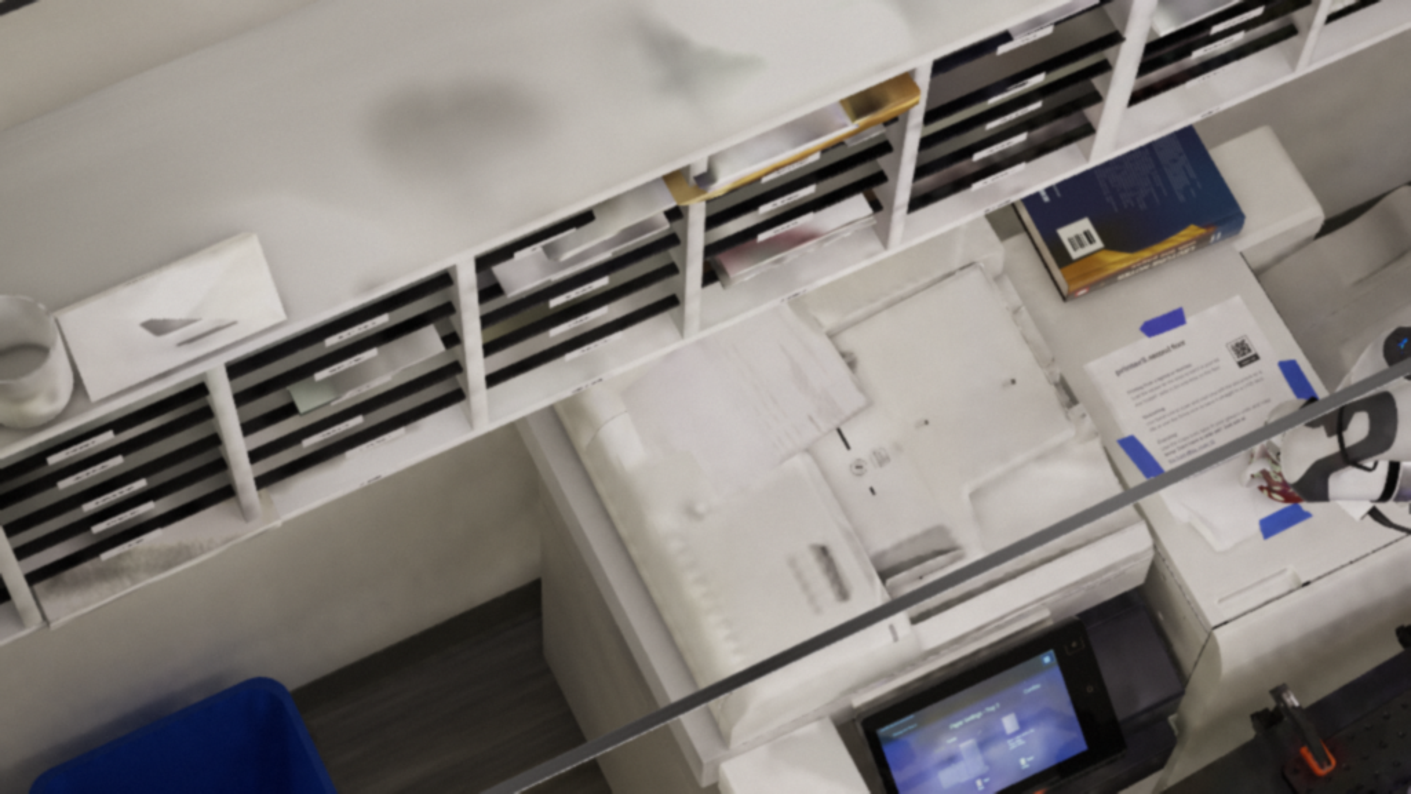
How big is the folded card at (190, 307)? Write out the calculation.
Actual size ≈ 19.1 cm
Edge pixels: (73, 357), (269, 274)
Apparent size = √((269 − 73)² + (357 − 274)²) = 213 px
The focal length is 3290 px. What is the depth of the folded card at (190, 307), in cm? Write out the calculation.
Distance from the camera = focal length × actual size ÷ apparent size = 3290 × 19.1 ÷ 213 = 295.0 cm
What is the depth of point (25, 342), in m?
3.00
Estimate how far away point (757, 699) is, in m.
3.59
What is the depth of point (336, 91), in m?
3.13
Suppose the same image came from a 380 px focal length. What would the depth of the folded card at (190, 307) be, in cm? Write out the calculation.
Distance from the camera = focal length × actual size ÷ apparent size = 380 × 19.1 ÷ 213 = 34.1 cm
